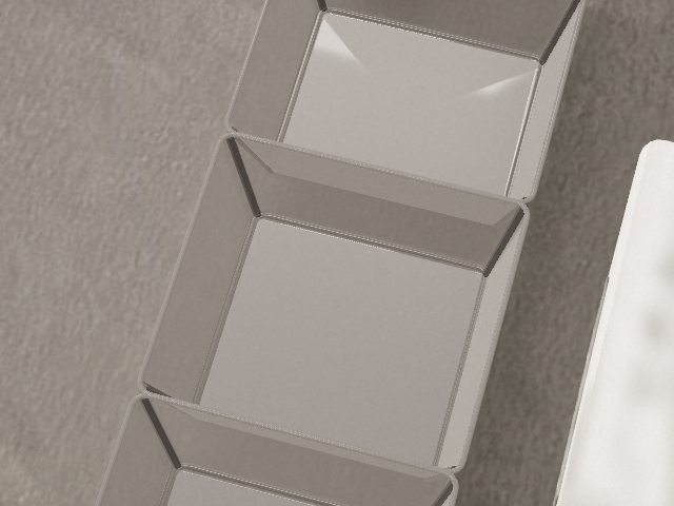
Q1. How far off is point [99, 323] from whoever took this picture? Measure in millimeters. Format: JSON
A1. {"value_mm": 770}

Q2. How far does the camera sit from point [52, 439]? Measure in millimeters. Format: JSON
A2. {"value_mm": 752}

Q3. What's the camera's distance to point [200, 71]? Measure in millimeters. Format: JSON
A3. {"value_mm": 814}

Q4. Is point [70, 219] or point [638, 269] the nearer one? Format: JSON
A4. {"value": "point [638, 269]"}

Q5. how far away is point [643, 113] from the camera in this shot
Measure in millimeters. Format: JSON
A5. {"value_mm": 802}

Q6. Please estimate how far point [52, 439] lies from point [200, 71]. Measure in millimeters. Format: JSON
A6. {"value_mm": 171}

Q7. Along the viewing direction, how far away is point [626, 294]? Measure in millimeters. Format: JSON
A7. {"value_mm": 350}

